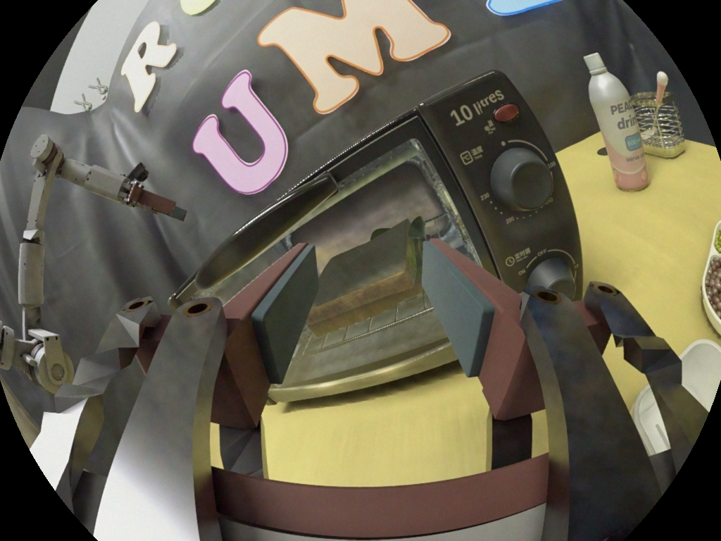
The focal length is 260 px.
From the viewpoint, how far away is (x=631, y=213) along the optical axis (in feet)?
0.63

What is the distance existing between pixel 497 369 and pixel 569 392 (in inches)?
1.15

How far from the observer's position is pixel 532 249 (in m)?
0.14

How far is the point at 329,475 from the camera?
0.19 m

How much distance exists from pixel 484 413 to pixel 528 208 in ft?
0.50

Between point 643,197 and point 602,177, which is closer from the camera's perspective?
point 643,197

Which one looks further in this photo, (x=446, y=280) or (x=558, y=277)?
(x=558, y=277)

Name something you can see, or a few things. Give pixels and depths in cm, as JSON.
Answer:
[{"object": "bottle", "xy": [635, 177], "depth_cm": 19.5}]

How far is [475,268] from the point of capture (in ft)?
0.22

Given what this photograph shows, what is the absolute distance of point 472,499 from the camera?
14 mm

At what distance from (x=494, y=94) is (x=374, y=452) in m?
0.27

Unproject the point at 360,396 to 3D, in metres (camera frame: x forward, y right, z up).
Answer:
(0.260, 0.000, -0.138)

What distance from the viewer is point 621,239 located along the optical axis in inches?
7.29

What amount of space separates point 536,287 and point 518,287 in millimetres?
135

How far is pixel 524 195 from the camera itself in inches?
4.37

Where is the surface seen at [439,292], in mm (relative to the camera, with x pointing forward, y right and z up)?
(82, 26, -7)

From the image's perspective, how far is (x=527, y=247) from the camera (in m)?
0.14

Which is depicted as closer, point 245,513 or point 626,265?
point 245,513
